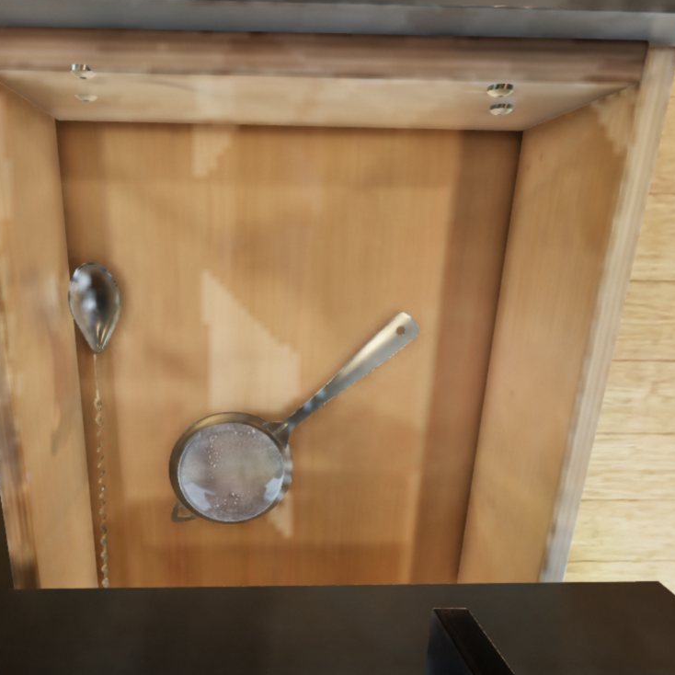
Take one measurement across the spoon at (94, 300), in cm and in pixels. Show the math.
Physical size ≈ 4.0 cm
Edges: (78, 267), (111, 334)
Apparent size = √((111 - 78)² + (334 - 267)²) = 75 px
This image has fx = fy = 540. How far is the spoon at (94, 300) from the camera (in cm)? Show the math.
Distance = focal length · physical size / apparent size = 540 · 4.0 / 75 = 28.8 cm
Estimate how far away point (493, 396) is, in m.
0.315
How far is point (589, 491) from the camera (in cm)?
103.1
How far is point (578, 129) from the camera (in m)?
0.234
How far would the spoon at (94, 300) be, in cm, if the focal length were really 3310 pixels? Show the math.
Distance = focal length · physical size / apparent size = 3310 · 4.0 / 75 = 176.5 cm
